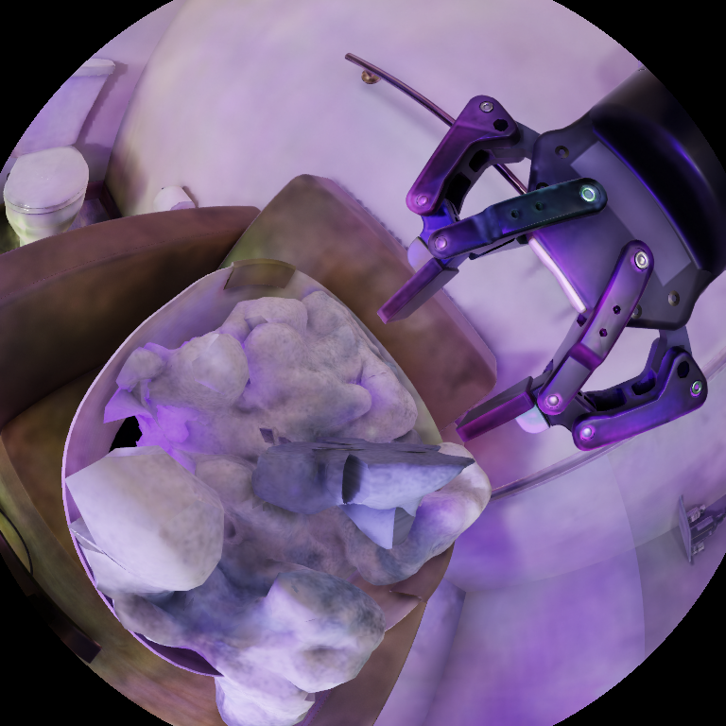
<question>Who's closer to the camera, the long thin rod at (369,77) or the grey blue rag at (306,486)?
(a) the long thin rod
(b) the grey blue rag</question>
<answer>(b)</answer>
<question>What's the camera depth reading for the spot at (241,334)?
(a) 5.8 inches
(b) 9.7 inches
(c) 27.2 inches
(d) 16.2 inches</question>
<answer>(b)</answer>
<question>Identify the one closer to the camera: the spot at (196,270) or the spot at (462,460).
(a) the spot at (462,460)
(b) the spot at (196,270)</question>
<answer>(a)</answer>
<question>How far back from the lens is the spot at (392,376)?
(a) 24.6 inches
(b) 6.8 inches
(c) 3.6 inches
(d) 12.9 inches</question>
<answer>(d)</answer>
